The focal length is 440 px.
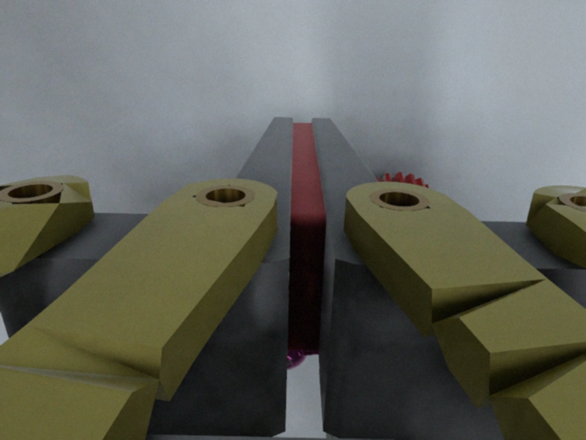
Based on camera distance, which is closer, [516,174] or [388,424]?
[388,424]

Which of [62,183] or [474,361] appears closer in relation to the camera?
[474,361]

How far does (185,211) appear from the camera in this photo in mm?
41

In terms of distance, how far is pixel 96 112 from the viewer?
4.83 inches

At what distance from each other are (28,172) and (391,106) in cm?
11.4

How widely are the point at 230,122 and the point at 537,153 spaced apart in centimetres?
9.2

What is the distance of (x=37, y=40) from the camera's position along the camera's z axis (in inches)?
4.27

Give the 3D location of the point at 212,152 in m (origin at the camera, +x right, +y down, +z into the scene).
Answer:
(-0.024, -0.020, 0.132)

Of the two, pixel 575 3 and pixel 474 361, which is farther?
pixel 575 3

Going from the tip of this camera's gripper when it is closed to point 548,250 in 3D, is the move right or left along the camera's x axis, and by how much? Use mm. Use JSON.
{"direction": "right", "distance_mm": 24}

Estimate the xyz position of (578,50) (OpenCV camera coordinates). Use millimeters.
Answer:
(71, -42, 109)

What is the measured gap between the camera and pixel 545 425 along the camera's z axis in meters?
0.020

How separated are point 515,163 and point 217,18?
0.096 m

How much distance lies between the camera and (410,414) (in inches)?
1.95

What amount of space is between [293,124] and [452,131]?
0.052 m

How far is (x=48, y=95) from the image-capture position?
0.119 metres

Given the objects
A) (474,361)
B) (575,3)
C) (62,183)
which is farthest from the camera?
(575,3)

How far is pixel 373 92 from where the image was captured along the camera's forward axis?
11.8 centimetres

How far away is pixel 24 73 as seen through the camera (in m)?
0.115

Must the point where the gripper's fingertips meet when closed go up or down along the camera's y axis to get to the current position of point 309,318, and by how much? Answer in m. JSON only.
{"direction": "down", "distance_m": 0.027}

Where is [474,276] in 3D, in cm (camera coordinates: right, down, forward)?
(1.3, 0.4, 3.1)

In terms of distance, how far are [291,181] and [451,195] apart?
0.095 m

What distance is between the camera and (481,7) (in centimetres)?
10.2

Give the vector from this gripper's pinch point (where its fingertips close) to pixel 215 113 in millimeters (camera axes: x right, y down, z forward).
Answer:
(-24, -17, 15)

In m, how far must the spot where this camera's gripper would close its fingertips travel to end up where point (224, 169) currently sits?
0.037

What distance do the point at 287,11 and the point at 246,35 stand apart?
0.012 metres

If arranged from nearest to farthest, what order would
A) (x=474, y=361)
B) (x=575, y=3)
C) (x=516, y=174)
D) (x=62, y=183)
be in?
(x=474, y=361)
(x=62, y=183)
(x=575, y=3)
(x=516, y=174)
